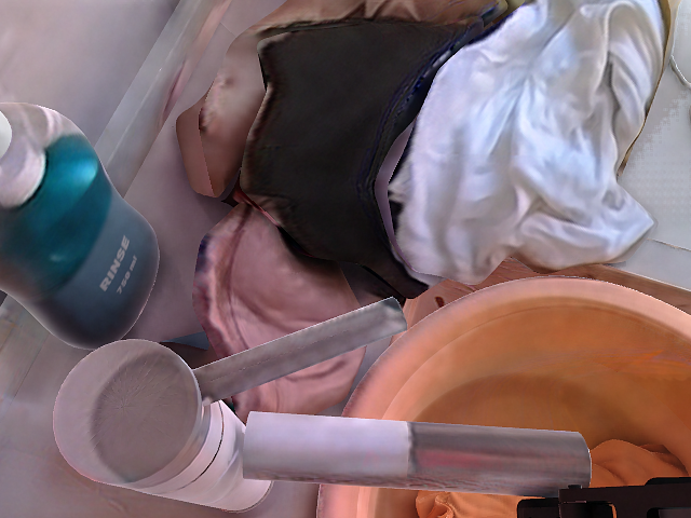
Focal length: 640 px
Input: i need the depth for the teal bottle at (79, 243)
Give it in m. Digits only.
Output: 0.345
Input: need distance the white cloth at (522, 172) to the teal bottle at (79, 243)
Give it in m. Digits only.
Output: 0.282
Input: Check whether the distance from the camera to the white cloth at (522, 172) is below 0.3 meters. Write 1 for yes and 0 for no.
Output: 0
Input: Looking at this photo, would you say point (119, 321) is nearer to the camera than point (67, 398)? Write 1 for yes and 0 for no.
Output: 0
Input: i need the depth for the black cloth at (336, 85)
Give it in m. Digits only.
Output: 0.408
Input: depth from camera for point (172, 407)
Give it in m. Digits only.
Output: 0.199
